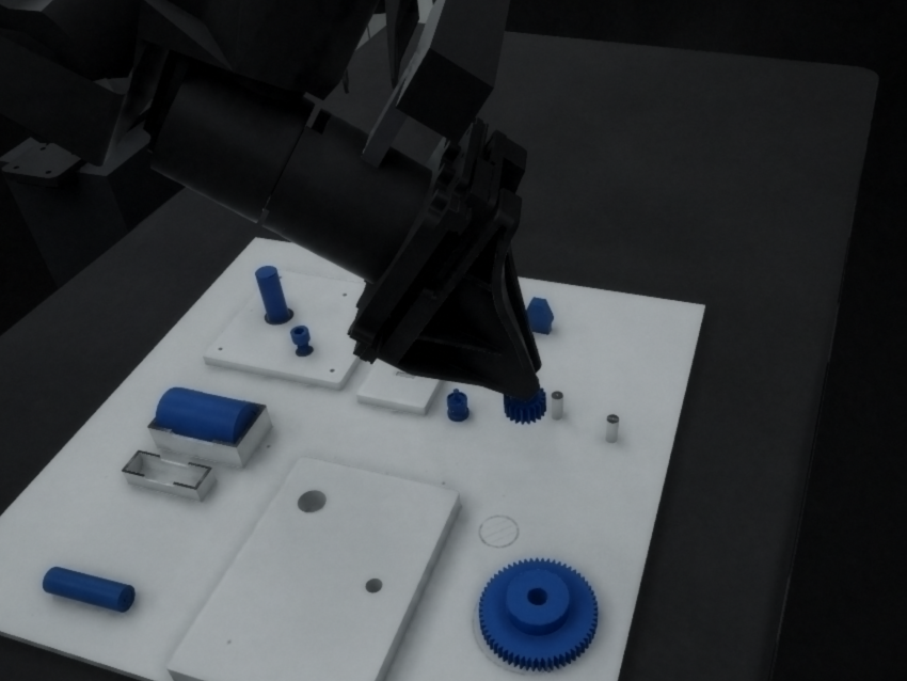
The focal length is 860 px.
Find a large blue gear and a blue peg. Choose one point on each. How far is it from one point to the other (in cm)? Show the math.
Large blue gear: at (543, 611), depth ≈ 43.6 cm
Blue peg: at (273, 305), depth ≈ 63.0 cm
Gap in the image plane ≈ 25.3 cm
Depth gap = 63.0 − 43.6 = 19.4 cm
Total distance = √(gap in the image plane² + depth gap²) = √(25.3² + 19.4²) = 31.9 cm
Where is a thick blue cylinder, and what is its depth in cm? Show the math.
Location: (196, 413)
Edges: (157, 406), (247, 425)
Span in the image = √((247 − 157)² + (425 − 406)²) = 92 px
Physical span ≈ 6.0 cm
Distance = focal length × physical span ÷ span in the image = 860 × 6.0 ÷ 92 = 56.1 cm
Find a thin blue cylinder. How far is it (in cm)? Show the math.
Location: (123, 602)
Edges: (43, 577), (133, 600)
Span in the image = √((133 − 43)² + (600 − 577)²) = 93 px
Physical span ≈ 5.1 cm
Distance = focal length × physical span ÷ span in the image = 860 × 5.1 ÷ 93 = 47.2 cm
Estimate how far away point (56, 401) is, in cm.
61.2
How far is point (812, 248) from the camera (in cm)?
69.7
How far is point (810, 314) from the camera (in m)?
0.636
